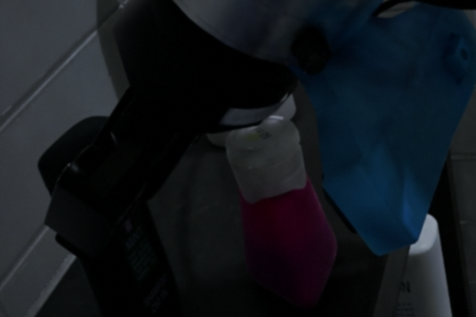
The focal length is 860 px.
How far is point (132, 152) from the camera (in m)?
0.338
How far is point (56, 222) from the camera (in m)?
0.357
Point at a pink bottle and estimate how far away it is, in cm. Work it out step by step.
Pixel: (284, 222)
Opposite edges: (242, 229), (319, 202)
Apparent size = √((319 − 242)² + (229 − 202)²) = 82 px
Real size ≈ 4.5 cm
Depth = focal length × real size / apparent size = 860 × 4.5 / 82 = 47.2 cm
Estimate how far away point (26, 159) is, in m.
0.523
